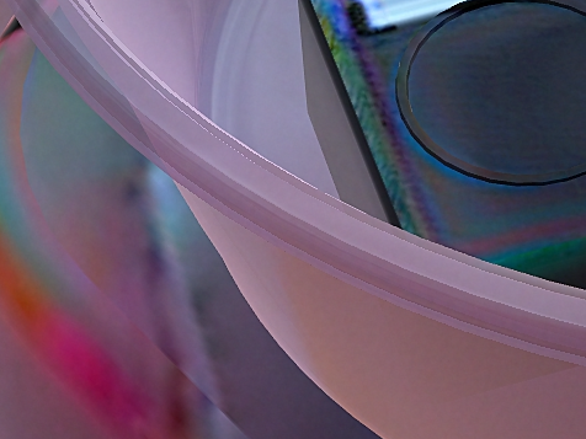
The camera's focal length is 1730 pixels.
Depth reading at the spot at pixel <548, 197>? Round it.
~26 centimeters

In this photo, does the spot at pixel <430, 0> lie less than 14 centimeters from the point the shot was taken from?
nope

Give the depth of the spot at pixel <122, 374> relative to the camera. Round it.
~30 centimeters

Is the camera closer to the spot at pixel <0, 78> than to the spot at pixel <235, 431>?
nope

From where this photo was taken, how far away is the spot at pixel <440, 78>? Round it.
~27 centimeters

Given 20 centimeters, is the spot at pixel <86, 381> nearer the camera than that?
nope

